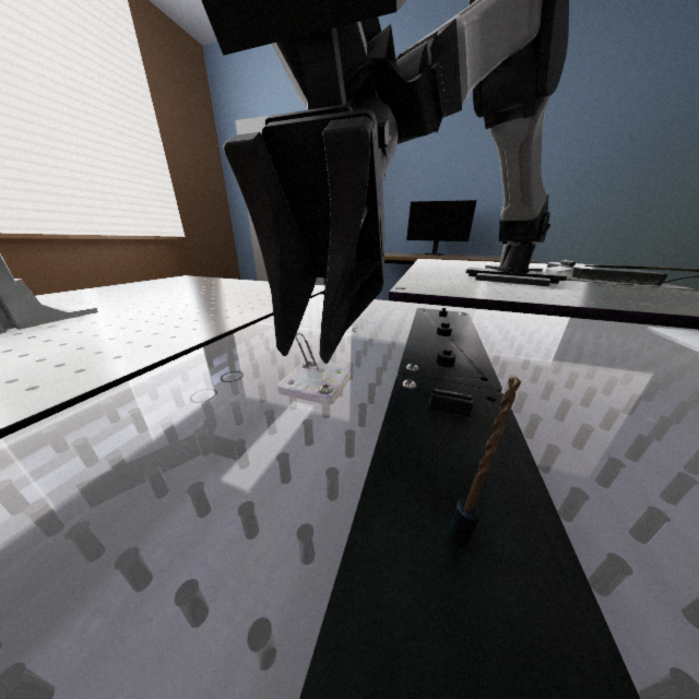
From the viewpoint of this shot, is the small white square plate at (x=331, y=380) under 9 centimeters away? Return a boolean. false
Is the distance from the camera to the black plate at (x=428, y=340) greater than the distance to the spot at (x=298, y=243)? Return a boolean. true
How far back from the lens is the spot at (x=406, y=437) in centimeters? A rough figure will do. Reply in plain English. The spot at (x=406, y=437) appears at a camera distance of 12 centimeters.
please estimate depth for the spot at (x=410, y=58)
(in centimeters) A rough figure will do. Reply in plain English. The distance from the camera to the spot at (x=410, y=58) is 19 centimeters.
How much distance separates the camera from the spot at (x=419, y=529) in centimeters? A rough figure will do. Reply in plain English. The spot at (x=419, y=529) has a depth from the camera of 8 centimeters.
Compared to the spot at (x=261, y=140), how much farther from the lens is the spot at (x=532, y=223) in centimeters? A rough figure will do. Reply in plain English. In this image, the spot at (x=532, y=223) is behind the spot at (x=261, y=140) by roughly 36 centimeters.
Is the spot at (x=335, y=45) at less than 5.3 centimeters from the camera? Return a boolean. false
